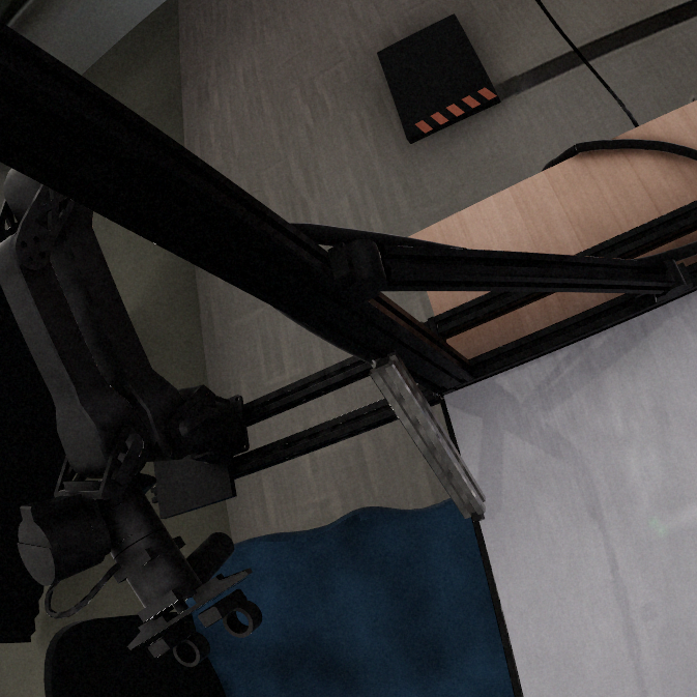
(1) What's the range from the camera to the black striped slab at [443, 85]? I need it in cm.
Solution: The camera sees the black striped slab at [443, 85] at a depth of 156.9 centimeters.
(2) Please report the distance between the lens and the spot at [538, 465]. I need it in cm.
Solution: Measured from the camera, the spot at [538, 465] is 47.6 centimeters away.
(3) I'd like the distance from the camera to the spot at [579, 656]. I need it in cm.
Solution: The scene depth at the spot at [579, 656] is 41.0 centimeters.
